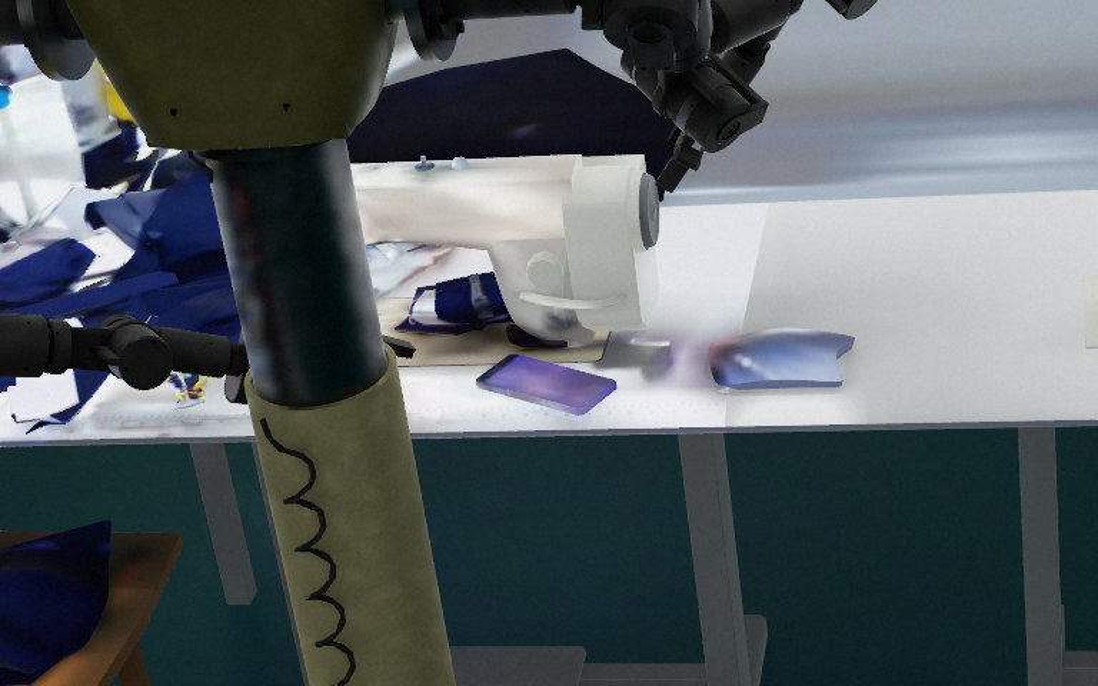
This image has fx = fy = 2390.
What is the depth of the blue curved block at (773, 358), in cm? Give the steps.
Actual size: about 15.5 cm
Endpoints: (709, 360), (840, 356)
Size in the image = sqrt((840 - 709)^2 + (360 - 356)^2) = 131 px
Distance from the camera = focal length * actual size / size in the image = 2390 * 15.5 / 131 = 282.8 cm
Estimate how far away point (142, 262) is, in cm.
326.5
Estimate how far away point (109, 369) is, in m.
2.536
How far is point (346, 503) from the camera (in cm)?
241.6
